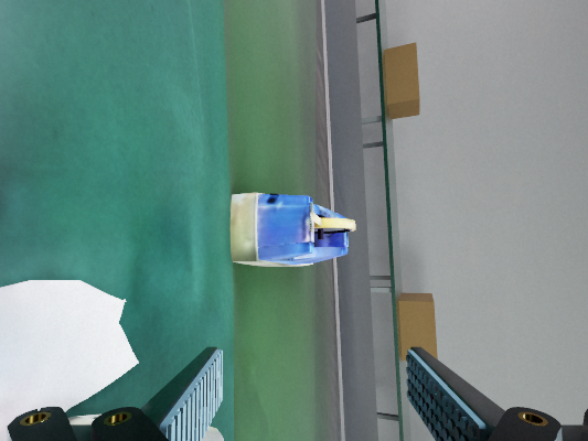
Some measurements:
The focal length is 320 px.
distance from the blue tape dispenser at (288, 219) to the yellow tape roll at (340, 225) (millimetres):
79
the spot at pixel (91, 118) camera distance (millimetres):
209
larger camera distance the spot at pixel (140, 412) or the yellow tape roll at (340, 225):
yellow tape roll at (340, 225)
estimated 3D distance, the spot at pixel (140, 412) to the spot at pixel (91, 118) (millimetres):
192
